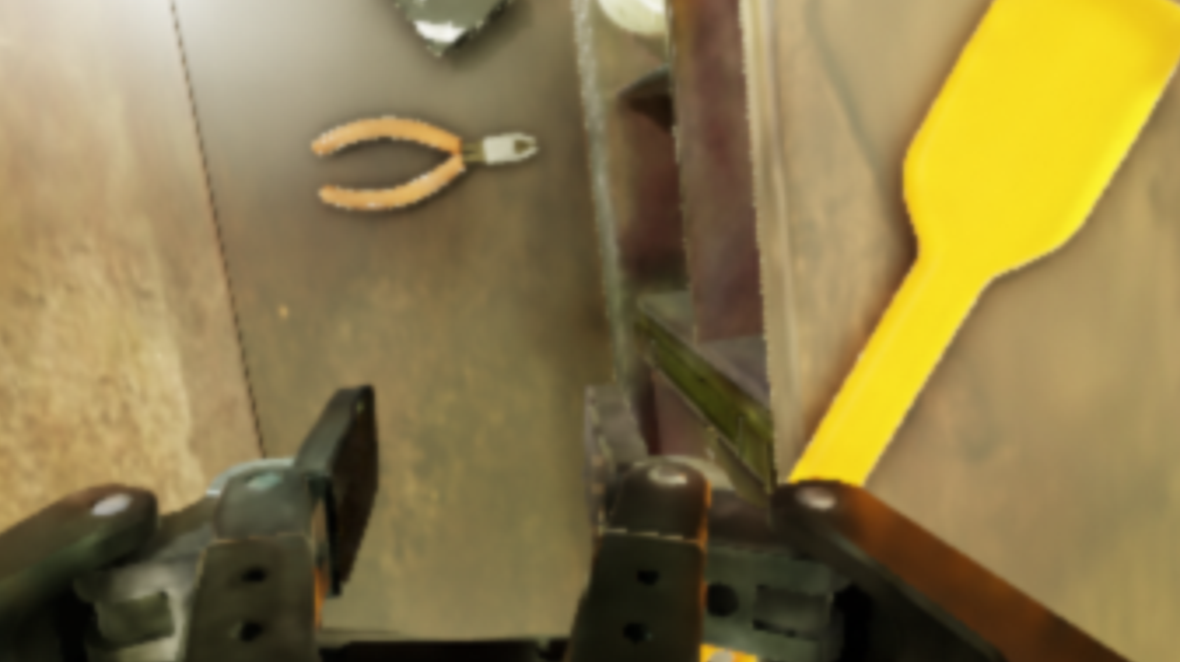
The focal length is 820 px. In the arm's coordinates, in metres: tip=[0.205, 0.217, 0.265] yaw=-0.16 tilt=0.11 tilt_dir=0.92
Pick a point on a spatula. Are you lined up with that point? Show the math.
Spatula: pixel (1052, 124)
Going straight down, the gripper lands at: (473, 259)
Gap right in the image: about 0.156 m
Gap up in the image: about 0.063 m
Image right, in the arm's axes = (cos(yaw), sin(yaw)) = (cos(-0.16), sin(-0.16)) = (0.987, -0.159)
Image up, in the arm's axes = (-sin(yaw), cos(yaw)) = (0.159, 0.987)
Move = gap right * image right + gap up * image up = 0.156 * (0.987, -0.159) + 0.063 * (0.159, 0.987) = (0.164, 0.037) m
Goal = tip + move = (0.205, 0.217) + (0.164, 0.037) = (0.369, 0.254) m
Distance to move = sqrt(0.164^2 + 0.037^2) = 0.168 m
Lined up (within 0.02 m)? 0.168 >= 0.02, so no
